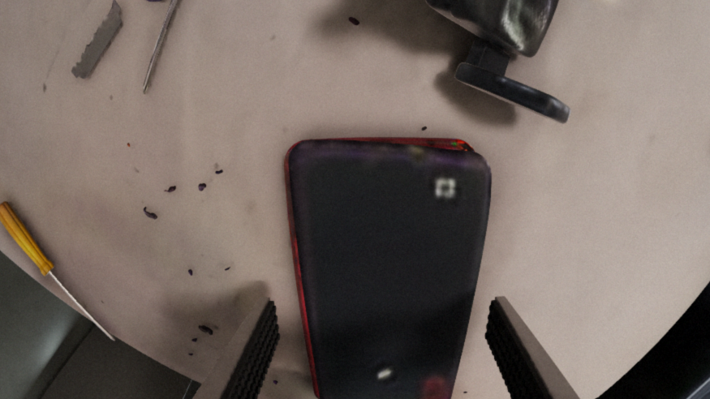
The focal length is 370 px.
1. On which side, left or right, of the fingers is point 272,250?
left
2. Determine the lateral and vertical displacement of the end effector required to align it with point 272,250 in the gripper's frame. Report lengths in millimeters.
53 left, 22 up
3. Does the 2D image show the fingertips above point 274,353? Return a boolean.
True
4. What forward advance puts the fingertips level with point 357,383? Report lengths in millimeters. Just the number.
12
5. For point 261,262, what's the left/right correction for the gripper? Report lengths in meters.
0.060 left
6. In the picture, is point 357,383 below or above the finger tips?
Below
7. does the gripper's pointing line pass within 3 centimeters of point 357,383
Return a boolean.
False
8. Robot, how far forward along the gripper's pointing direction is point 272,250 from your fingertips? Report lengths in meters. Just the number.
0.011
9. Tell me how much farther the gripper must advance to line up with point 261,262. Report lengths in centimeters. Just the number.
1.2
